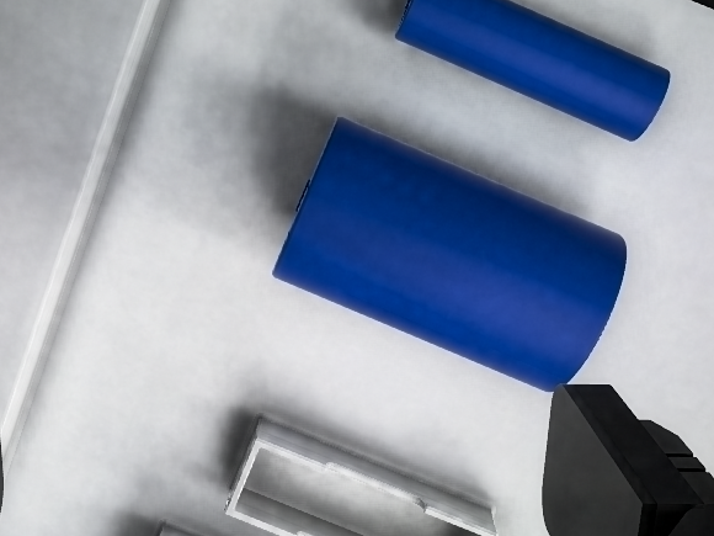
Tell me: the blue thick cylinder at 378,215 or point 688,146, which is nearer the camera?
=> The blue thick cylinder at 378,215 sits closer.
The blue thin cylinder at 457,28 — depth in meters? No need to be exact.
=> Around 0.20 metres.
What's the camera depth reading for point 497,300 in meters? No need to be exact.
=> I'd estimate 0.19 metres.
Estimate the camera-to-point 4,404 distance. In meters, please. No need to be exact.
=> It's roughly 0.22 metres from the lens.
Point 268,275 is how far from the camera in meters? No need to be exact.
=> About 0.22 metres.
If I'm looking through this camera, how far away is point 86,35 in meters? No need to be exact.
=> The camera is 0.20 metres from point 86,35.
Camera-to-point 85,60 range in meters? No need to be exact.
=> 0.20 metres or so.
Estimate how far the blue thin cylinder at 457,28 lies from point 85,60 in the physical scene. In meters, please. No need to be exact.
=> Roughly 0.07 metres.
